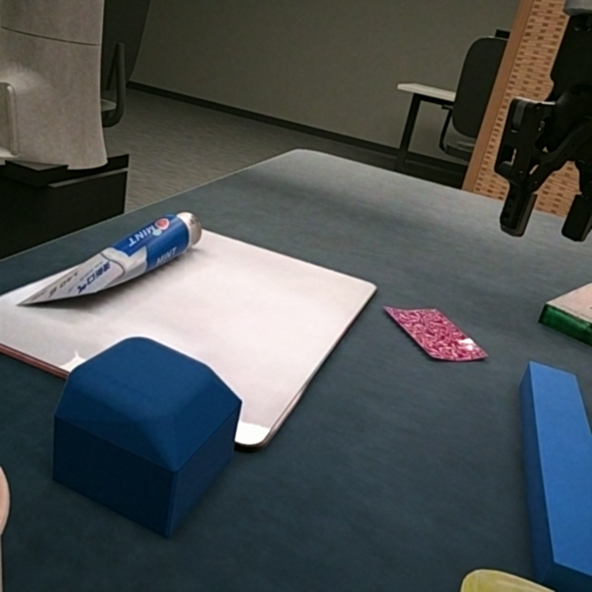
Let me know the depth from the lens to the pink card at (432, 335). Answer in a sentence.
The camera sees the pink card at (432, 335) at a depth of 50.5cm.
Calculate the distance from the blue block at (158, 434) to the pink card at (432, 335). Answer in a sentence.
The segment joining the blue block at (158, 434) and the pink card at (432, 335) has a length of 31.3cm.
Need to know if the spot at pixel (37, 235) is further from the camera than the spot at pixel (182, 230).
Yes.
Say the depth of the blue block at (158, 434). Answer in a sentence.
Along the camera's viewing axis, the blue block at (158, 434) is 24.5cm out.
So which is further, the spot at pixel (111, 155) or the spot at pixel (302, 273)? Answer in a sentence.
Between the spot at pixel (111, 155) and the spot at pixel (302, 273), the object deeper in the scene is the spot at pixel (111, 155).
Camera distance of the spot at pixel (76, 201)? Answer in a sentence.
The z-distance from the camera to the spot at pixel (76, 201) is 72.3cm.
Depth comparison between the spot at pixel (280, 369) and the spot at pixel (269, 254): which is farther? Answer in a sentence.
Out of the spot at pixel (280, 369) and the spot at pixel (269, 254), the one further from the camera is the spot at pixel (269, 254).
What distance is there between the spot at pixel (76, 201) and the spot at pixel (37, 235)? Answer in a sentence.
The real-world distance between the spot at pixel (76, 201) and the spot at pixel (37, 235) is approximately 6.0cm.
